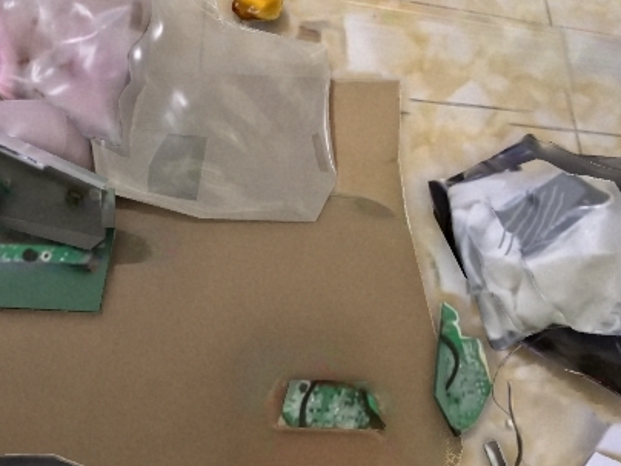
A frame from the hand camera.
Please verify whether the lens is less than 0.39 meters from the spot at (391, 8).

no

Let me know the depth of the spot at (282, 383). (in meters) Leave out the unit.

0.488

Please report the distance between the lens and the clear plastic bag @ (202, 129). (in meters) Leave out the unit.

0.521

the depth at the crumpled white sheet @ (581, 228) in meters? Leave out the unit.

0.532

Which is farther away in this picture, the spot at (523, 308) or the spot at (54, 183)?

spot at (523, 308)

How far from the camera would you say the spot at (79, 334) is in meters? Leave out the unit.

0.463

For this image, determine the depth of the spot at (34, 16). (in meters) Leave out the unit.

0.494

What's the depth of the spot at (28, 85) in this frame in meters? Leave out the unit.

0.490

